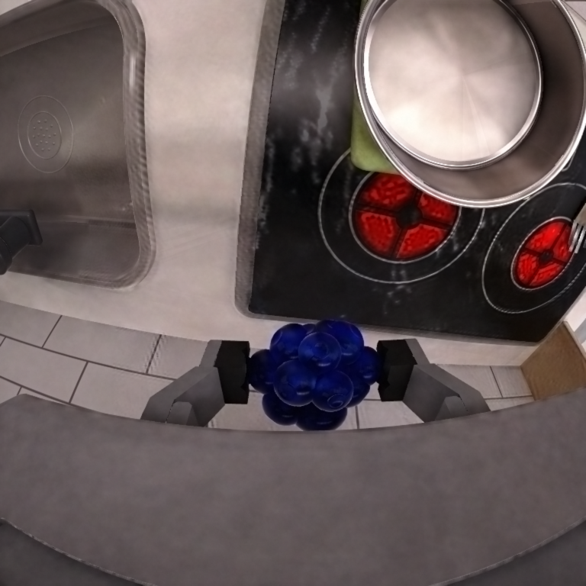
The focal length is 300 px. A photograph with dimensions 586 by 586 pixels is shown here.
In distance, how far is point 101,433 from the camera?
5.5cm

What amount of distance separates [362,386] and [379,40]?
0.422 ft

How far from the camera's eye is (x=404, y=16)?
0.242ft

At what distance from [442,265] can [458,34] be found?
0.125m

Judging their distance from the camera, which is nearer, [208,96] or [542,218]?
[208,96]

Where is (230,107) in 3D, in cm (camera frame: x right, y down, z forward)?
(-2.7, -8.1, 11.2)

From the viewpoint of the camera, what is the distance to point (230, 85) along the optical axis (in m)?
0.105

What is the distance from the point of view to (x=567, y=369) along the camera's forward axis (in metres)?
0.185

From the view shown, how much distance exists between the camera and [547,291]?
173mm

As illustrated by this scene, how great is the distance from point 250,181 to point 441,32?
0.355 ft

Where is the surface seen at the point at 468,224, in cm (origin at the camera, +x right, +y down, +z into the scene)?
(9.7, -3.8, 14.3)

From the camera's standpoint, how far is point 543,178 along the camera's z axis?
0.089m

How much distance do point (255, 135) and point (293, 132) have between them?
0.054 ft

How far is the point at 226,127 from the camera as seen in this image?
0.119m

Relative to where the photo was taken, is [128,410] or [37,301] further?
[37,301]

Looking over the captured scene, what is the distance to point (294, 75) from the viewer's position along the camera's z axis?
100 millimetres

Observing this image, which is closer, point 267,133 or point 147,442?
point 147,442
